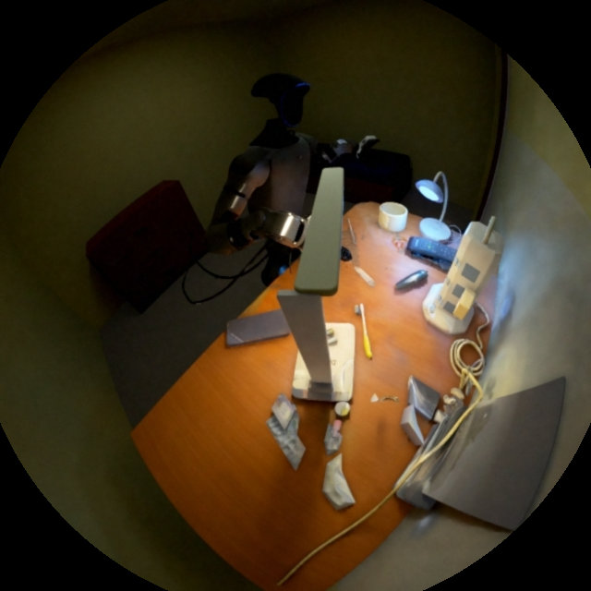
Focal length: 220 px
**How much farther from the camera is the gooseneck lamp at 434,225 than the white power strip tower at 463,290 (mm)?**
280 millimetres

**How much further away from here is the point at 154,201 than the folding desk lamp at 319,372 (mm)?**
1078 millimetres

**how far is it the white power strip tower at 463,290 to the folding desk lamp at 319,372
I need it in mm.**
338 millimetres

